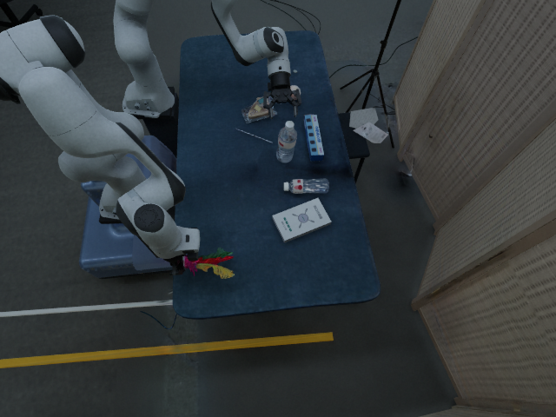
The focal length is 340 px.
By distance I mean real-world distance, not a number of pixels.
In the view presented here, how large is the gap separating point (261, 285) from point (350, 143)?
97.3cm

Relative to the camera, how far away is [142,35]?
46.86 inches

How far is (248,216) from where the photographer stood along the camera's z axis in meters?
1.299

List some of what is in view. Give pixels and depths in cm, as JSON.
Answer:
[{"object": "white box", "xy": [305, 221], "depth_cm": 126.7}, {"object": "blue cookie box", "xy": [312, 136], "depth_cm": 142.1}, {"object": "papers", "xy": [367, 132], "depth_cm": 183.6}, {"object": "colourful feather shuttlecock", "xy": [223, 271], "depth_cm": 108.5}, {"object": "black tripod", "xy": [373, 76], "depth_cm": 219.4}, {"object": "tan package", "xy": [247, 115], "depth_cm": 149.5}]

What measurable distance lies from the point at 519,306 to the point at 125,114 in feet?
4.537

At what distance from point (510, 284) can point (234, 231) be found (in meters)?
0.957

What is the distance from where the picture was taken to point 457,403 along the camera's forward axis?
65.86 inches

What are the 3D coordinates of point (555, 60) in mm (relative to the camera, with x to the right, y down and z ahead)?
(942, -503, 1170)

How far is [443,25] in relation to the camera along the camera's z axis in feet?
5.780

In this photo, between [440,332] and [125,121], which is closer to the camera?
[125,121]

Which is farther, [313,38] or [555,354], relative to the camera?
[313,38]

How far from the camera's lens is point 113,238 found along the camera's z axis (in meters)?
1.720

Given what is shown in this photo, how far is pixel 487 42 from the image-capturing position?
55.89 inches

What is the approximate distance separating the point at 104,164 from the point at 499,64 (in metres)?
1.515

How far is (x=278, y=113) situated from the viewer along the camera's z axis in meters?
1.532

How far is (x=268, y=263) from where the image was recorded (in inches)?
47.92

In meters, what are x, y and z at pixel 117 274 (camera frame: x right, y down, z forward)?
(-0.830, 0.339, 1.785)
